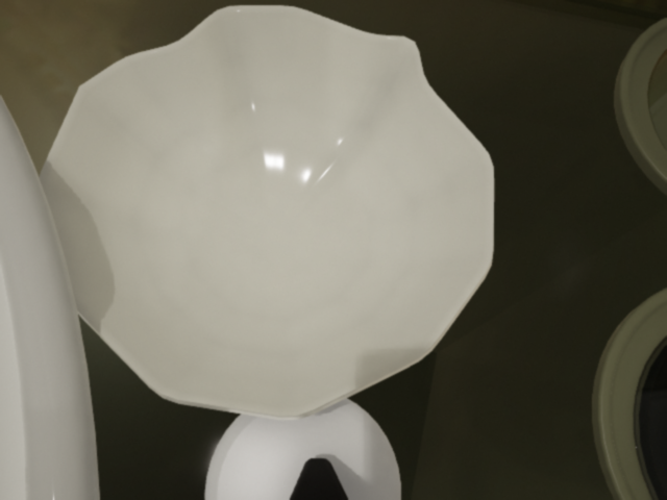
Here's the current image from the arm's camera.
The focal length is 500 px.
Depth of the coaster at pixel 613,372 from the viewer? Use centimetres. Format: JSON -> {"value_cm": 12.7}
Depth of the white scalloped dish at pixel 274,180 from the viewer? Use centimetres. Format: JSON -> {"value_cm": 13.8}
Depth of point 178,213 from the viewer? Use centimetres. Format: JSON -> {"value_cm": 13.0}
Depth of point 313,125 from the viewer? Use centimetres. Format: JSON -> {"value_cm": 13.6}
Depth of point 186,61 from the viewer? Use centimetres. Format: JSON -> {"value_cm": 12.2}
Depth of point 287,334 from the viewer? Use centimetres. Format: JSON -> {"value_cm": 11.8}
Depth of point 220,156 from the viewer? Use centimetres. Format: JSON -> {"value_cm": 13.5}
